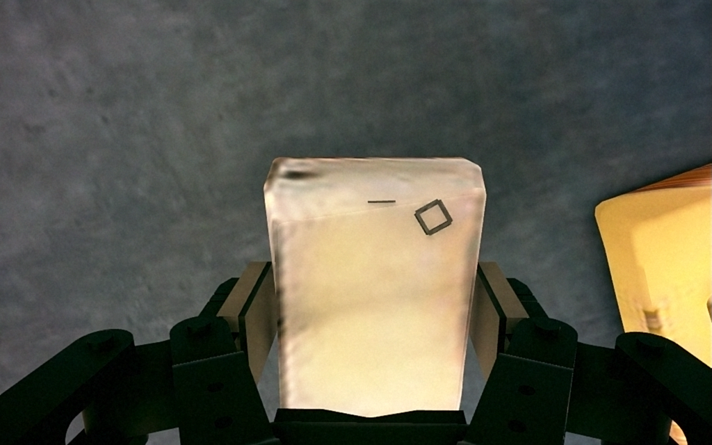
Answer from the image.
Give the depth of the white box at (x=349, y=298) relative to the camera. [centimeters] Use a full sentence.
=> From the viewpoint of this photo, the white box at (x=349, y=298) is 14.0 cm away.
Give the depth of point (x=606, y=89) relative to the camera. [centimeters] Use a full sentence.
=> From the viewpoint of this photo, point (x=606, y=89) is 20.4 cm away.
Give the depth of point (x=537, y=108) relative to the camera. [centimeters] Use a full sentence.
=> From the viewpoint of this photo, point (x=537, y=108) is 20.6 cm away.
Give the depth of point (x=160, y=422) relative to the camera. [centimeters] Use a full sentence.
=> From the viewpoint of this photo, point (x=160, y=422) is 10.7 cm away.
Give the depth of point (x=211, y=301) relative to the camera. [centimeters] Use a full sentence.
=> From the viewpoint of this photo, point (x=211, y=301) is 13.4 cm away.
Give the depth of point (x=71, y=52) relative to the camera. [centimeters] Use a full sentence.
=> From the viewpoint of this photo, point (x=71, y=52) is 20.6 cm away.
